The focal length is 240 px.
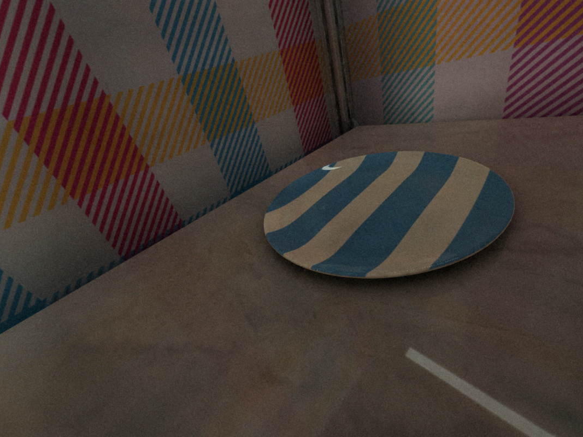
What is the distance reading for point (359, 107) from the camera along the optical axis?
487mm

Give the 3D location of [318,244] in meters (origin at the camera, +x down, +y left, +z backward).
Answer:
(0.022, -0.022, -0.196)

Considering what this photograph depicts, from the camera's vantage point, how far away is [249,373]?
0.426 ft

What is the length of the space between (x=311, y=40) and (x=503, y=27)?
27.1cm

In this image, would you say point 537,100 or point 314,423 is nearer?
point 314,423

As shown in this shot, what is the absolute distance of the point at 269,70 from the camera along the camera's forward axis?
1.280ft

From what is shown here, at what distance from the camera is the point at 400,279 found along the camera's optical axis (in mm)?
155

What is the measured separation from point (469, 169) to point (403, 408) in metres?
0.21

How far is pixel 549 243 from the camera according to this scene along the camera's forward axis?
149mm

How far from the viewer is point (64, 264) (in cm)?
27.9

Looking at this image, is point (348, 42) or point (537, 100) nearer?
point (537, 100)

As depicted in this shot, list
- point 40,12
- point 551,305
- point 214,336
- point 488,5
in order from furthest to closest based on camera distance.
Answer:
point 488,5 > point 40,12 > point 214,336 > point 551,305

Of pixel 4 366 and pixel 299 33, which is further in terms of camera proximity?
pixel 299 33

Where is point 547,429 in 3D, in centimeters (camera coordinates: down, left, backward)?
(7.4, -9.0, -8.7)

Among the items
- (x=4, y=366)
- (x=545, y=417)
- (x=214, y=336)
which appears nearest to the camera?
(x=545, y=417)

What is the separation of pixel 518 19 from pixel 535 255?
31.4cm

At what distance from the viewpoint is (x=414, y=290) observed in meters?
0.15

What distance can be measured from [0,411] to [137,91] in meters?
0.30

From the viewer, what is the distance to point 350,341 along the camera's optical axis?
13.0 cm

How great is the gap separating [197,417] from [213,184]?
305 millimetres

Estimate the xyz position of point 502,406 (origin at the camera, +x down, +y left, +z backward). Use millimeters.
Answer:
(72, -81, -94)

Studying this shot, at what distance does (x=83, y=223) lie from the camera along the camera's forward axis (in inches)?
11.07

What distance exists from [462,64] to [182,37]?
1.235 feet
